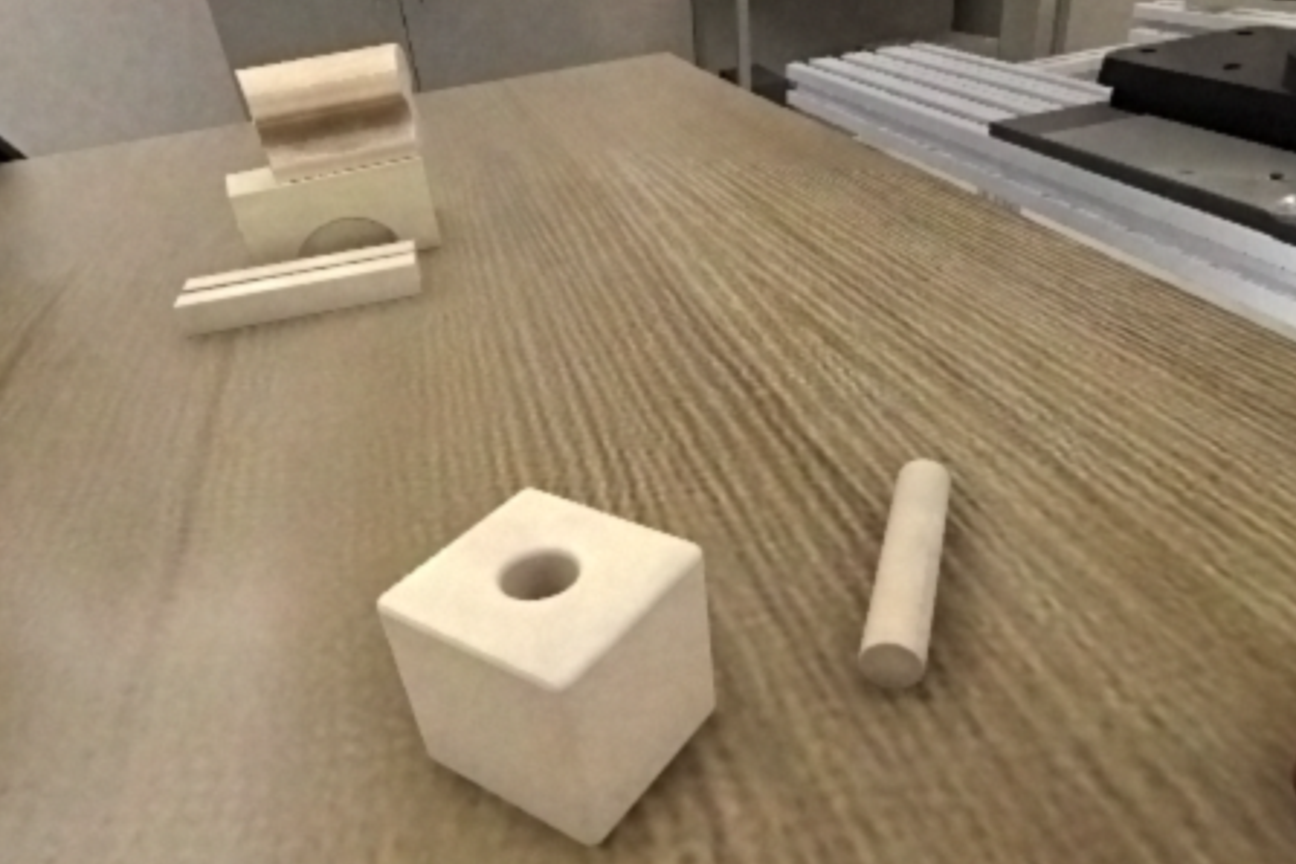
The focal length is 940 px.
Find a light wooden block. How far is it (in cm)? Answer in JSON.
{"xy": [581, 679], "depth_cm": 10.0}
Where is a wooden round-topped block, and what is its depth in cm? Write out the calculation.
Position in the image: (282, 102)
Opposite edges: (255, 127), (411, 96)
Size in pixels = sqrt((411 - 255)^2 + (127 - 96)^2) = 159 px
Real size ≈ 4.8 cm
Distance = focal length * real size / size in pixels = 940 * 4.8 / 159 = 28.4 cm
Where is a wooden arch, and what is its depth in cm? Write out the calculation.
Position in the image: (285, 218)
Opposite edges: (235, 219), (431, 201)
Size in pixels = sqrt((431 - 235)^2 + (219 - 201)^2) = 197 px
Real size ≈ 6.1 cm
Distance = focal length * real size / size in pixels = 940 * 6.1 / 197 = 29.1 cm
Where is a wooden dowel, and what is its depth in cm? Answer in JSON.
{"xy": [891, 639], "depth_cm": 12.6}
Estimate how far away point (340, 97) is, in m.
0.282
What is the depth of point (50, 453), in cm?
22.1
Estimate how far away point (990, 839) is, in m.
0.110
